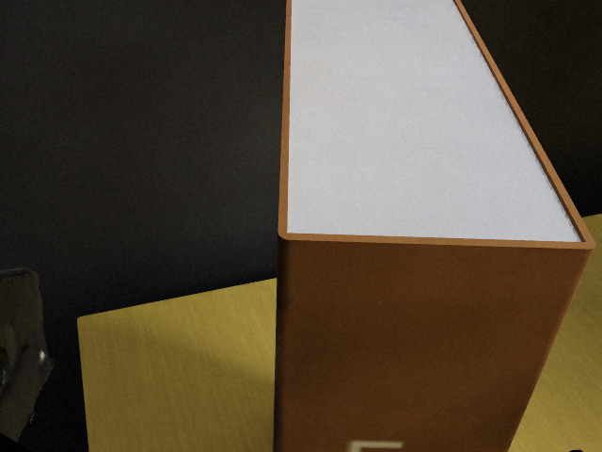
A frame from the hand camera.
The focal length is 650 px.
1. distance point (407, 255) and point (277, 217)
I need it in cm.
Estimated: 40.4 cm.
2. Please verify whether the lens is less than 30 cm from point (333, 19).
yes
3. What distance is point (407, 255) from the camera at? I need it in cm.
8.3 cm, roughly.
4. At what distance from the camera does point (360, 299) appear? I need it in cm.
8.8 cm or so.
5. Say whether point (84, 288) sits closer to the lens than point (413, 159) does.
no
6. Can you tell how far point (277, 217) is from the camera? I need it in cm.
48.5 cm from the camera.
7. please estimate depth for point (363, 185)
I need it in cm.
Estimated at 9.3 cm.
